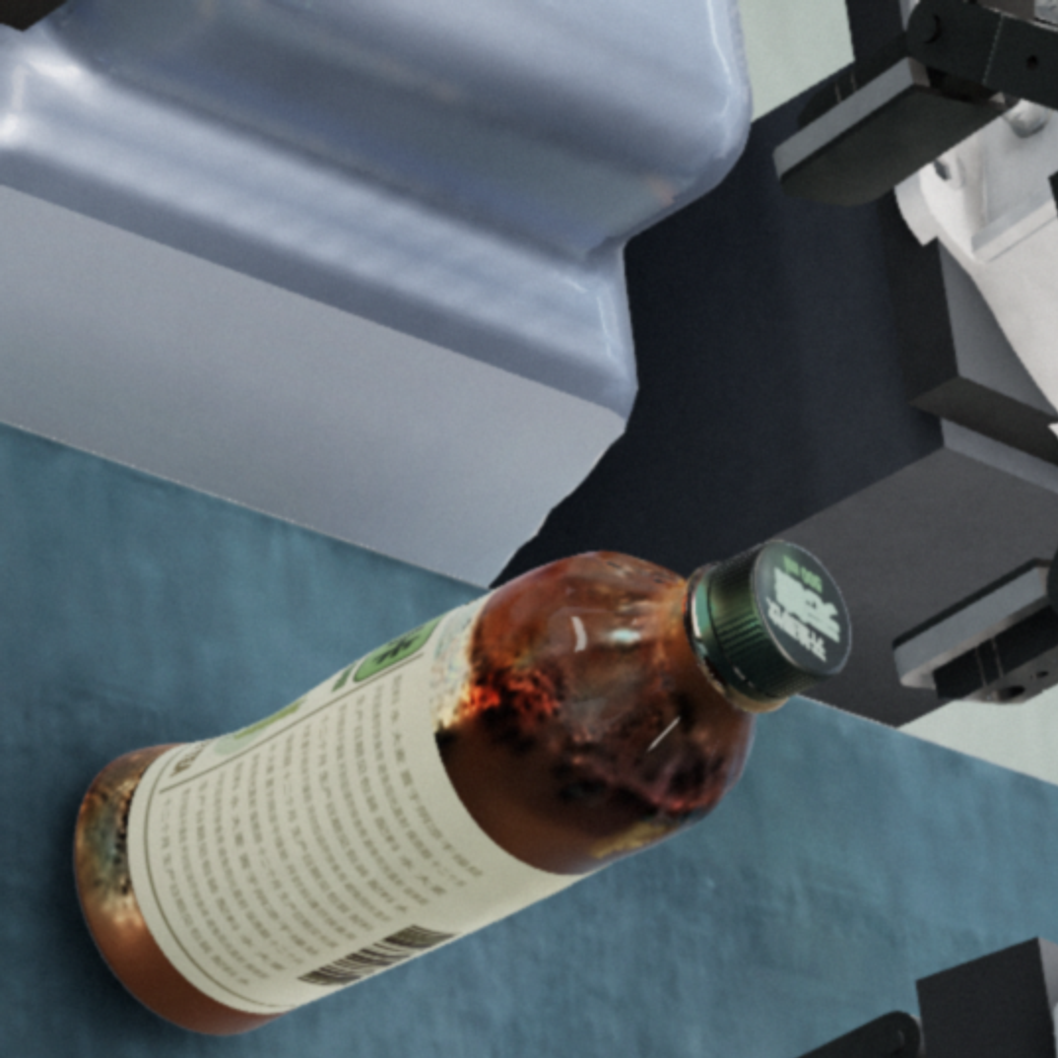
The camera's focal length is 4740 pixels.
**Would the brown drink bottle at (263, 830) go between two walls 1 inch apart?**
no

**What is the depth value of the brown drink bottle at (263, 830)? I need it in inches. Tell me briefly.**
Approximately 39.6 inches.

